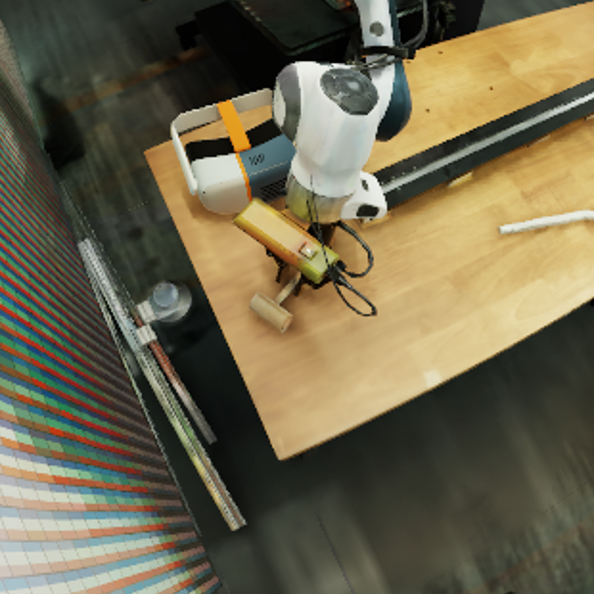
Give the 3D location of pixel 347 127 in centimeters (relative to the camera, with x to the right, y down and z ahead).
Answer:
(5.8, -18.1, 58.0)

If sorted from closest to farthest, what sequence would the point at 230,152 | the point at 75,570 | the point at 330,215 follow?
the point at 75,570
the point at 330,215
the point at 230,152

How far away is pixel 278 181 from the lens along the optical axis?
864mm

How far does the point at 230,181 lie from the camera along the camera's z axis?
834 mm

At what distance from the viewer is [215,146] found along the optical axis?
0.860 metres

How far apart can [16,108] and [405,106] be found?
132.2 centimetres

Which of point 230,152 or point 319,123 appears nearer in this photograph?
point 319,123

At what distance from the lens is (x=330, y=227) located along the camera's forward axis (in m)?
0.716

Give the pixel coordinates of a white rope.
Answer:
(539, 223)

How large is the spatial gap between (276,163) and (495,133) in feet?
1.305

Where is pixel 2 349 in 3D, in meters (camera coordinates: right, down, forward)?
(-0.404, 0.074, 0.692)

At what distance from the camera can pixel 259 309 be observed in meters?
0.828

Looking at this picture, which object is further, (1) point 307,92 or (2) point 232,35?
(2) point 232,35

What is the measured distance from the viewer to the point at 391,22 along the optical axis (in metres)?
0.652

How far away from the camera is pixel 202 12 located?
6.117 ft

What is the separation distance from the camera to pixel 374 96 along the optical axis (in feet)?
1.920

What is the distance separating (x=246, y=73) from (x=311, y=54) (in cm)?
23.5

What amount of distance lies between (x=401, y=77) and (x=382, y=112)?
56mm

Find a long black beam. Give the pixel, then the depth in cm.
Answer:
[527, 123], 93.8 cm
